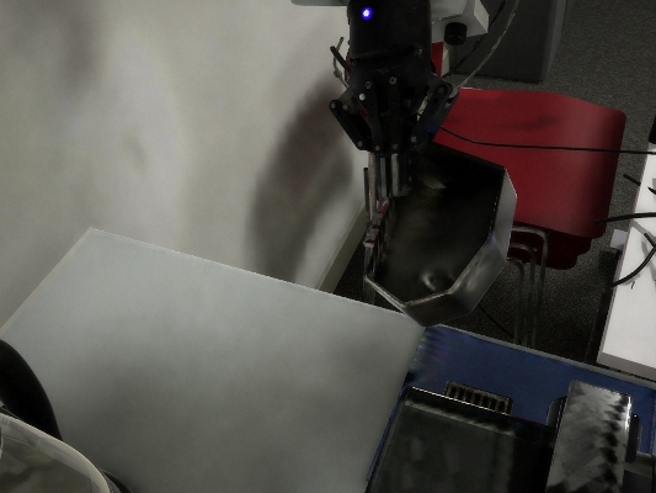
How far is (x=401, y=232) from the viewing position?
1.823 feet

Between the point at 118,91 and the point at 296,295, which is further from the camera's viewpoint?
the point at 118,91

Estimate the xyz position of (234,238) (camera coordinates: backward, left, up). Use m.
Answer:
(-1.332, 0.202, 0.017)

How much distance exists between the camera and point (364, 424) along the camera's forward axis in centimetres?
67.0

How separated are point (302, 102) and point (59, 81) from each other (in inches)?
28.76

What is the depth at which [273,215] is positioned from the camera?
1.476 meters

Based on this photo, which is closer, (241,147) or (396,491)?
(396,491)

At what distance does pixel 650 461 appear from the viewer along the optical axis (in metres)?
0.374

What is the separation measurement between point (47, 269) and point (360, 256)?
4.070 feet

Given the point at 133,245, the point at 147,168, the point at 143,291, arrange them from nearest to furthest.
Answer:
the point at 143,291 → the point at 133,245 → the point at 147,168

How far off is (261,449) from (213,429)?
2.46 inches

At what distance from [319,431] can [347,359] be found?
9.4 centimetres

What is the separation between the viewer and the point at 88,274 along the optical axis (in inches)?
34.51

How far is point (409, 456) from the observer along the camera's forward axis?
39.5cm

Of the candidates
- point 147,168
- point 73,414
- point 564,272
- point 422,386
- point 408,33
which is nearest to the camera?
point 408,33

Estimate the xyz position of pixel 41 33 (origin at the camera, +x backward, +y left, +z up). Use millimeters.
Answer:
(-782, 362, 268)

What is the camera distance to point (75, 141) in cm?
87.1

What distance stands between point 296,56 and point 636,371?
0.961 m

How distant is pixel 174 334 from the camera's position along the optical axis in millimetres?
785

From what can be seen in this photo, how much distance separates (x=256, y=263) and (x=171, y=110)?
1.625ft

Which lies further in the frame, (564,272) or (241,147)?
(564,272)

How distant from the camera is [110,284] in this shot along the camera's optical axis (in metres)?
0.858

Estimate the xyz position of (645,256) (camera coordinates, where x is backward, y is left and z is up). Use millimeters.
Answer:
(-937, -485, -16)
